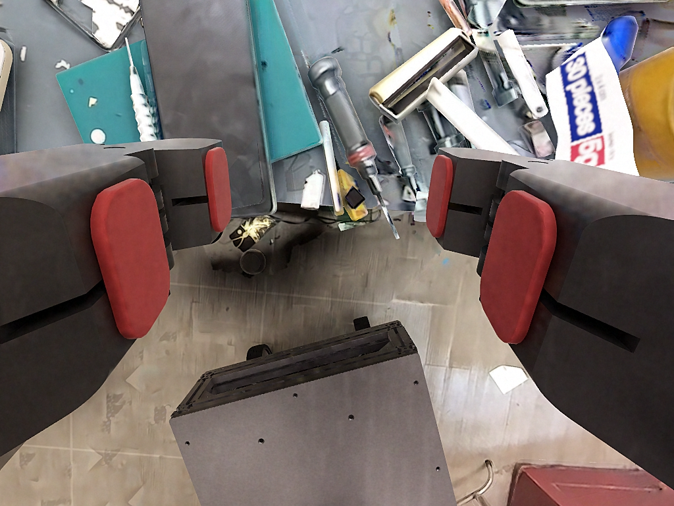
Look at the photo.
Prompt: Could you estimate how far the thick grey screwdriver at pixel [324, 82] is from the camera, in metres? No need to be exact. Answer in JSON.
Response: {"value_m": 0.23}

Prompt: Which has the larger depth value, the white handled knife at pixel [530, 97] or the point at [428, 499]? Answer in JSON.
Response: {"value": "point at [428, 499]"}

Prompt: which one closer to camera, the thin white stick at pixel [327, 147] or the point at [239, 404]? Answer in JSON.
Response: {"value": "thin white stick at pixel [327, 147]"}

